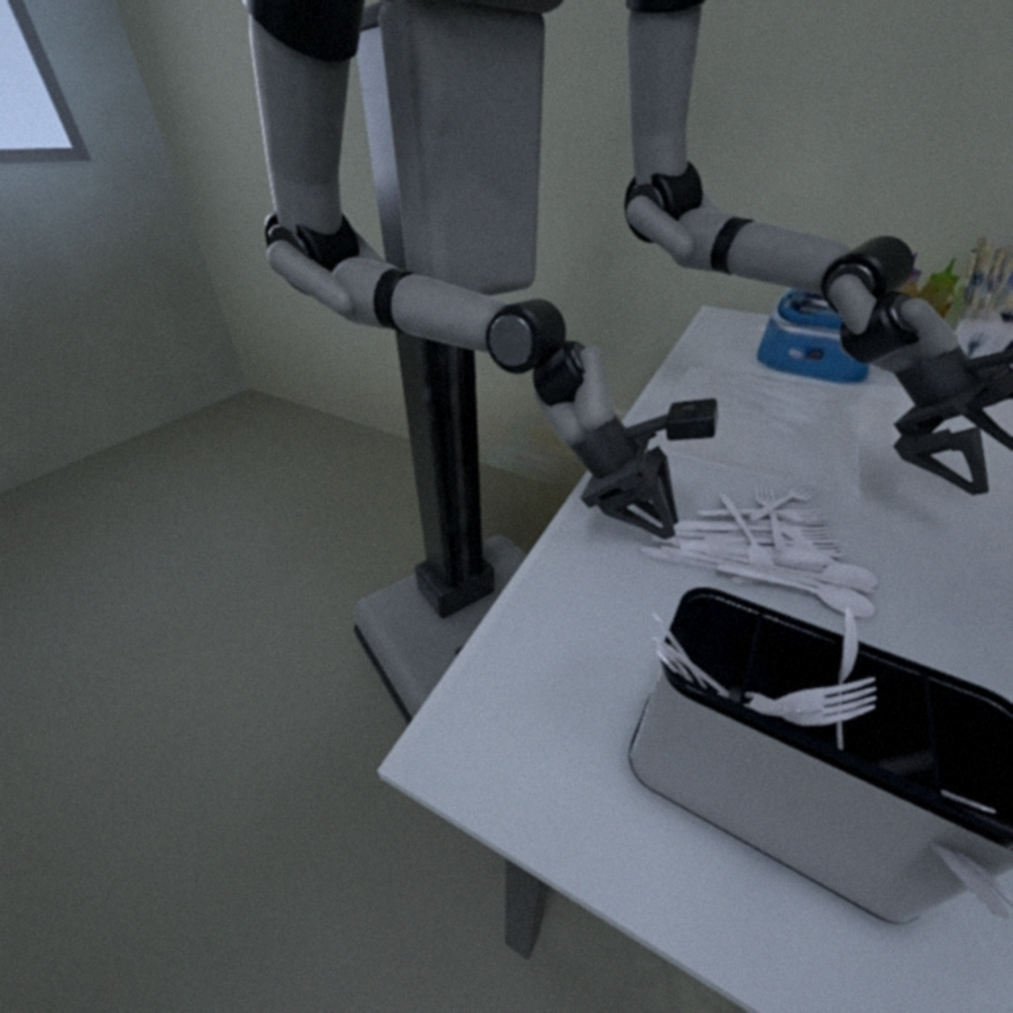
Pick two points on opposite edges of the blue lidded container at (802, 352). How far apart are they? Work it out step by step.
Physical size ≈ 8.2 cm
Opposite edges: (810, 375), (822, 331)
Size in the image = √((822 - 810)² + (375 - 331)²) = 46 px
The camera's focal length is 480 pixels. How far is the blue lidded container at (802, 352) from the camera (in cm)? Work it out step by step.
Depth = focal length × physical size / size in the image = 480 × 8.2 / 46 = 85.6 cm
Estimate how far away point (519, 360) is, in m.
0.46
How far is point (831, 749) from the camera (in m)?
0.24
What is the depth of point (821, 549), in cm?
53.8
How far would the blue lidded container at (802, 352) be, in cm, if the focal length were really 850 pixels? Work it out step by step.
Depth = focal length × physical size / size in the image = 850 × 8.2 / 46 = 151.5 cm
